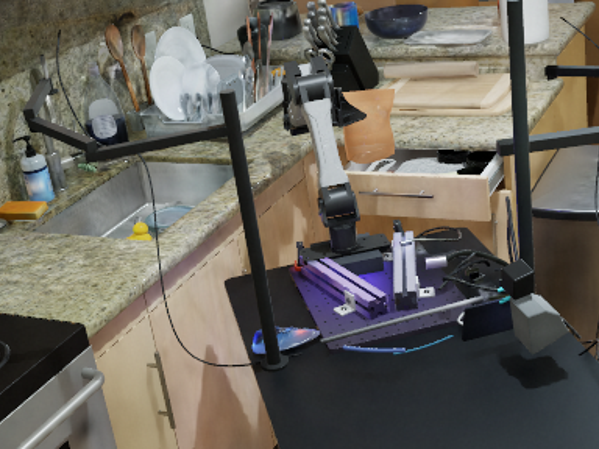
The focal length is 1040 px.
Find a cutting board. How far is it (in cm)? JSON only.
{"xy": [404, 95], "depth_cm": 301.7}
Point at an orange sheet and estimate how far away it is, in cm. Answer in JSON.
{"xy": [378, 136], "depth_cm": 271.2}
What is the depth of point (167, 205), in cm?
285.9
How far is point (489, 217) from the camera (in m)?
2.595
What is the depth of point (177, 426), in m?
2.415
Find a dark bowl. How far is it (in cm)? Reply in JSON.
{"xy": [386, 27], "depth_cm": 326.8}
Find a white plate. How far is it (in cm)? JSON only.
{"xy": [167, 70], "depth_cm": 305.5}
